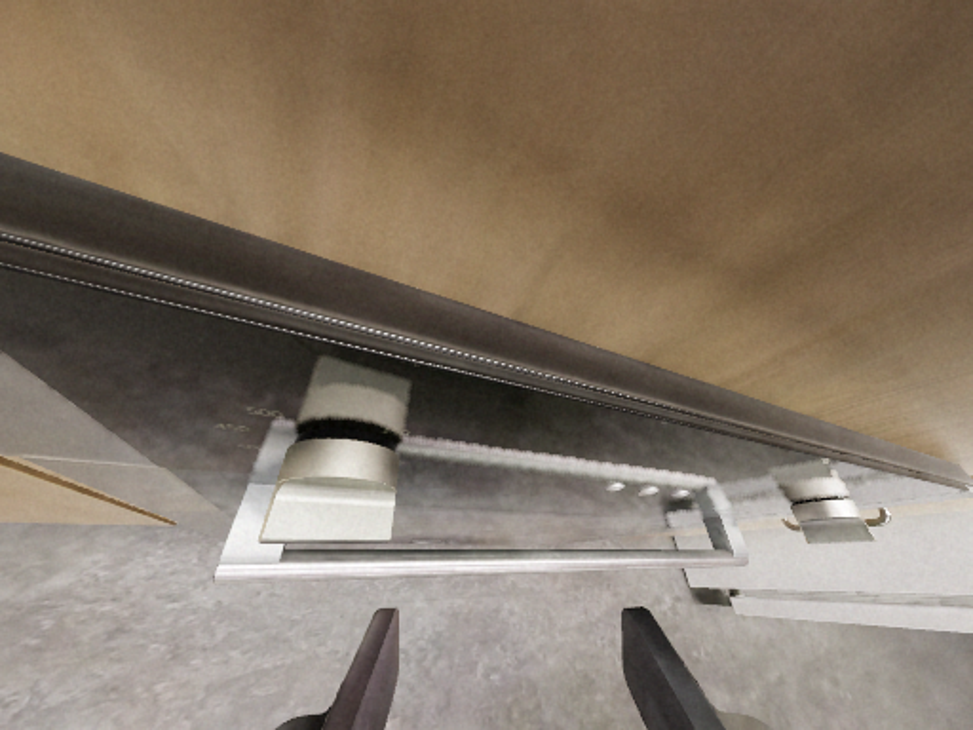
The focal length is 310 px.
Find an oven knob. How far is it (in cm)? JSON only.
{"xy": [816, 525], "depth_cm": 24.3}
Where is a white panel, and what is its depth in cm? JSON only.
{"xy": [877, 609], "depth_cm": 64.7}
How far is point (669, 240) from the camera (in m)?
0.074
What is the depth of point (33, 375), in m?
0.070
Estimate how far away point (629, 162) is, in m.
0.060
